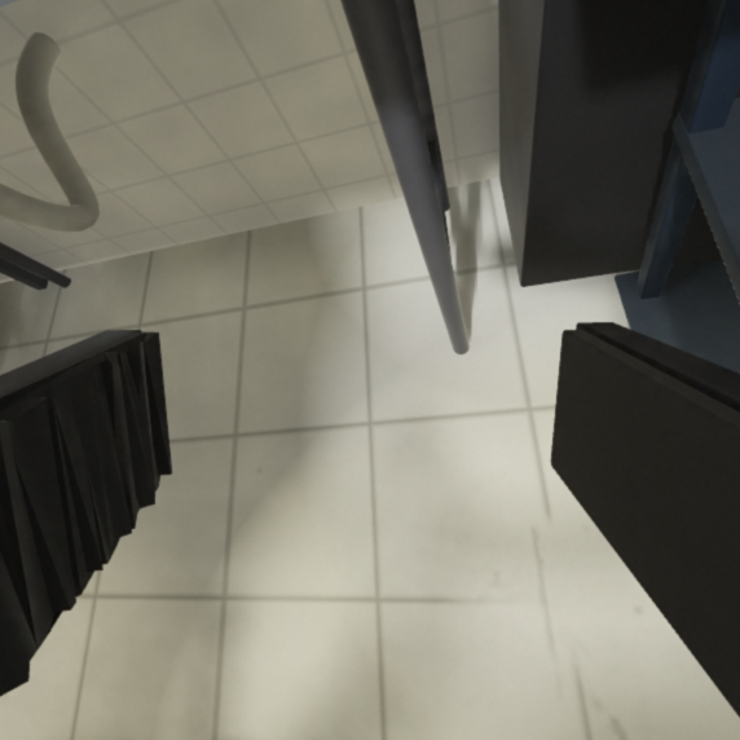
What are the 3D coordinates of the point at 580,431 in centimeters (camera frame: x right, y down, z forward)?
(3.4, 0.9, 7.5)

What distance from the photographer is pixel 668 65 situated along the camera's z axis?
43.1 cm

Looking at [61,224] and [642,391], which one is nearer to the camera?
[642,391]

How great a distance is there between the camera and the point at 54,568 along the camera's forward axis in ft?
0.181

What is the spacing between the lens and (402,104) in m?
0.319

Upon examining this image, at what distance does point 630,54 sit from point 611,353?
1.718 ft

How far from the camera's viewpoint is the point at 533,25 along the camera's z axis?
0.420m

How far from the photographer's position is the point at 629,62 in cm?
42.6

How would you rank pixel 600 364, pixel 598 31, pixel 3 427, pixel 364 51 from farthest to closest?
1. pixel 598 31
2. pixel 364 51
3. pixel 600 364
4. pixel 3 427

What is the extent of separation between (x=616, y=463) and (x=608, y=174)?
2.175ft

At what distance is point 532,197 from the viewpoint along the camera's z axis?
2.066ft

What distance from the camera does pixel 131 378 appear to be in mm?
72

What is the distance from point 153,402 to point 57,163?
79.1 centimetres

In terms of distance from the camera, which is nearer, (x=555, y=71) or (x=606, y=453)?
(x=606, y=453)

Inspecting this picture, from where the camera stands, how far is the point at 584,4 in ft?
1.207

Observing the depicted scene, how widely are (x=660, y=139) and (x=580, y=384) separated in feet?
2.073

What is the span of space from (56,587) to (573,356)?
8.0 cm

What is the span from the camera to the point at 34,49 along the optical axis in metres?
0.612

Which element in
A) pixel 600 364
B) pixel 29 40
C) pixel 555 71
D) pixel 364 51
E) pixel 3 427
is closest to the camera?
pixel 3 427

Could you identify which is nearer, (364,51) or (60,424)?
(60,424)

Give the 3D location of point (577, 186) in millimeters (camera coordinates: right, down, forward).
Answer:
(294, -263, 612)

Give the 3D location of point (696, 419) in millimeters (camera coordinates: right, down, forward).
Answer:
(35, 5, 49)
